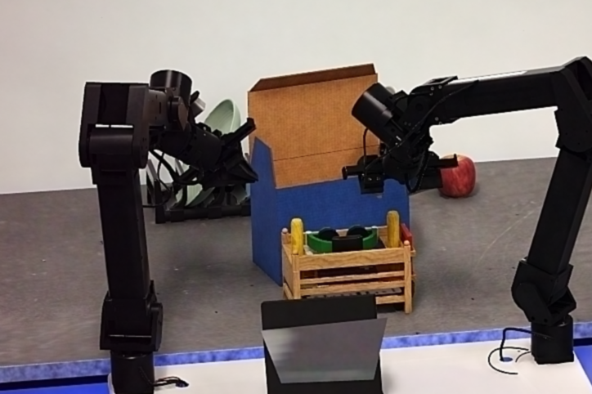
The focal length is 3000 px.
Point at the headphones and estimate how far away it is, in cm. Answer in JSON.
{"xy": [360, 239], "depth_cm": 446.5}
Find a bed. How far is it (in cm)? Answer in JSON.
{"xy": [290, 280], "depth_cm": 446.8}
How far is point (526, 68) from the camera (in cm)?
512.3
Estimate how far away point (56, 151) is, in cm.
503.2
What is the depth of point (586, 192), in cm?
420.2
